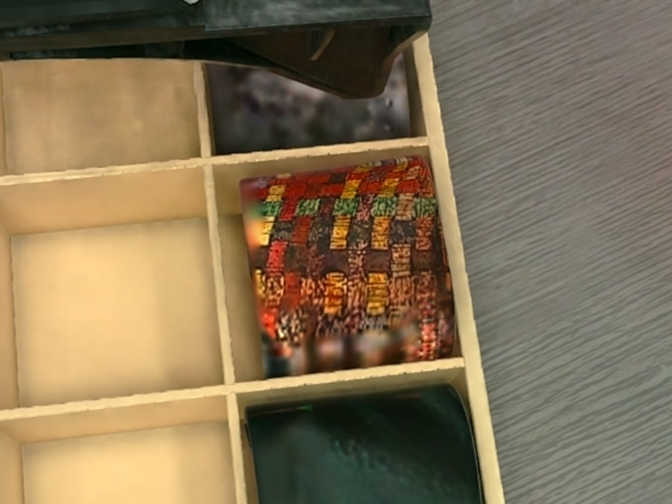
Which lies at the greater depth: the surface at 269,17 or the surface at 599,299? The surface at 599,299
What's the camera depth reading for the surface at 668,200, in inches? 17.6 inches
What is the depth value of the surface at 380,354, in inches? 14.4 inches
More than 8 inches between the camera and the surface at 340,480? (Y/N) Y
Find the distance between the surface at 201,304 and the camera. In inches, please. 16.4 inches
How far does the camera sit from the surface at 558,316, in inches? 16.9 inches
how far between the surface at 558,316 and the surface at 668,200
In inches, please. 2.6 inches
